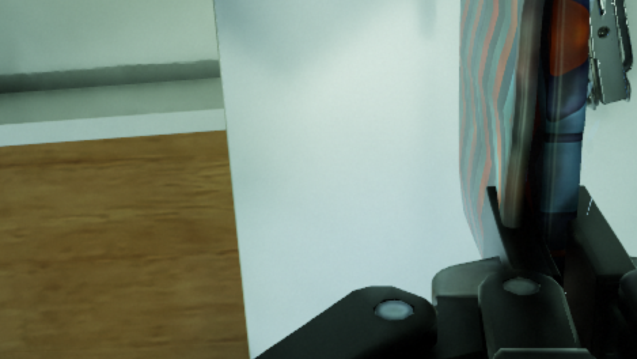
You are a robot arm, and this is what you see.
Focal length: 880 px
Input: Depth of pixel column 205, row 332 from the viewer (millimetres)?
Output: 1241 millimetres
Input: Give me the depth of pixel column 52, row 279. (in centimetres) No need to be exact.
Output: 122 centimetres
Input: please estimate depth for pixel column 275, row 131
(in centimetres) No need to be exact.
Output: 37 centimetres
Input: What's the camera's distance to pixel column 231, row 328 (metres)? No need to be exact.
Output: 1.24 metres
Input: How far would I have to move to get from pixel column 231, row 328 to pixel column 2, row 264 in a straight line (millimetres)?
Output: 325 millimetres
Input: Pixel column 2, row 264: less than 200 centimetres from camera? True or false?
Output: True
